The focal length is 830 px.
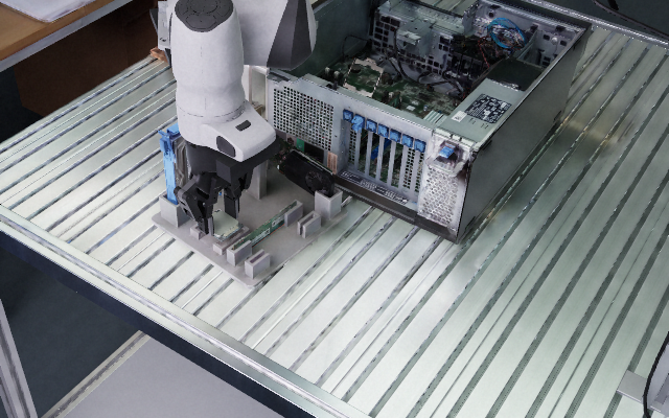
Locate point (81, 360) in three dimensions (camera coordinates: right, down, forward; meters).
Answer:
(-0.632, 0.377, 2.078)

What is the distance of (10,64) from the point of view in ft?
5.90

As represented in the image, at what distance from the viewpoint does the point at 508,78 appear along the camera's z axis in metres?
1.28

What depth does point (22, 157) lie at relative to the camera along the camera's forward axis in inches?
53.38

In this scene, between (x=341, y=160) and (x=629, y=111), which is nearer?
(x=341, y=160)

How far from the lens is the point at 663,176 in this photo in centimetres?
140.2

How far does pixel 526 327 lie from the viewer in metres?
1.13

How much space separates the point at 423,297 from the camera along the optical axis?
3.840 ft

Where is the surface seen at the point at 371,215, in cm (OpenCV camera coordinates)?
(5.7, 1.0, 128.8)

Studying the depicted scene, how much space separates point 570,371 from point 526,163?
438 mm

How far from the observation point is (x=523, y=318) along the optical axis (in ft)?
3.76

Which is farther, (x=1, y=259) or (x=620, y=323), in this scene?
(x=1, y=259)

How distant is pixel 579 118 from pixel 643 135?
114 millimetres

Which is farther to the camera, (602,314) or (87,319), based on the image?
(87,319)

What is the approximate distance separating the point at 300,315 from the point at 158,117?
20.26 inches

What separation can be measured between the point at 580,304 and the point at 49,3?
1.34 meters

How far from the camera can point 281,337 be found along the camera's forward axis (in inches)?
43.78
